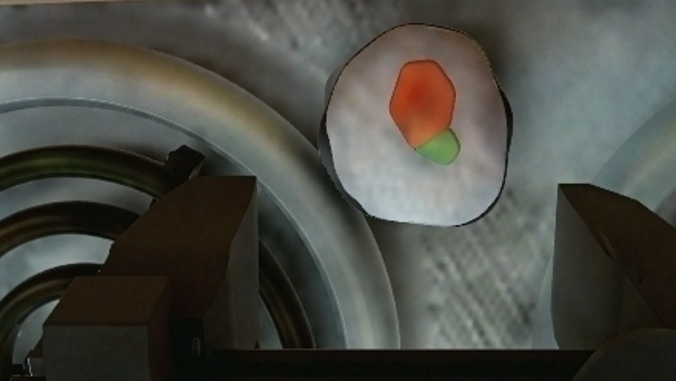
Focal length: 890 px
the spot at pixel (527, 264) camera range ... 18.9 centimeters
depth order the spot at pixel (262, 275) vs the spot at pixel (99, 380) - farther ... the spot at pixel (262, 275)
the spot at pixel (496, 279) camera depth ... 19.0 centimeters
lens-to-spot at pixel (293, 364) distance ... 11.3 centimeters
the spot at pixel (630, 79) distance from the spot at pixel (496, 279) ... 5.0 centimeters
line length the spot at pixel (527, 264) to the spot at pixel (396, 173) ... 4.6 centimeters
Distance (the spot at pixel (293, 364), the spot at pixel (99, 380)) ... 2.4 centimeters
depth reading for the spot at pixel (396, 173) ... 16.0 centimeters
